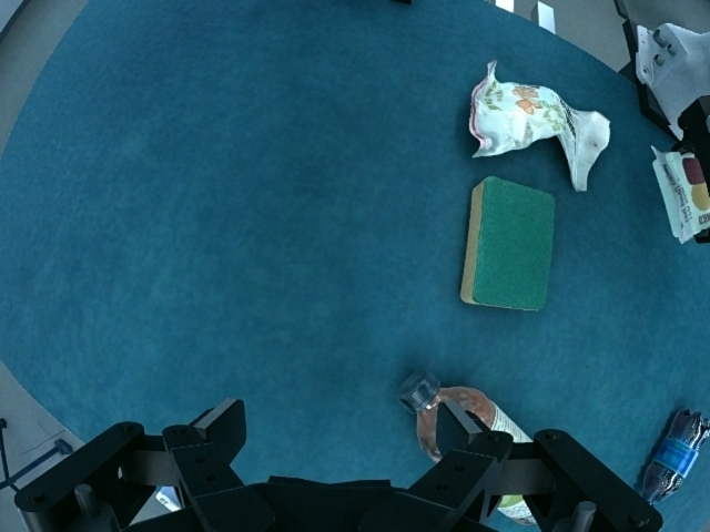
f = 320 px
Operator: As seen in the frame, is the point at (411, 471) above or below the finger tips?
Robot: below
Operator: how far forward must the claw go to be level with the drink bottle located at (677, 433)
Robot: approximately 3.6 in
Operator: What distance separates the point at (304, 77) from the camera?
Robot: approximately 10.9 in
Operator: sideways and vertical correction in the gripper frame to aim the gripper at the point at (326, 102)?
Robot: 0.8 in to the left / 9.1 in up
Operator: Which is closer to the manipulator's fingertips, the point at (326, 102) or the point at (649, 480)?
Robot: the point at (326, 102)
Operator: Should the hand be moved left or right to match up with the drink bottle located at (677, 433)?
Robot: right
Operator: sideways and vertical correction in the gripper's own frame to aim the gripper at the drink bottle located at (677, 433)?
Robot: 16.0 in to the right / 5.3 in down
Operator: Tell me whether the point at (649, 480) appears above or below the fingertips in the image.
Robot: below
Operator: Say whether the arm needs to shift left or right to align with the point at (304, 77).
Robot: left
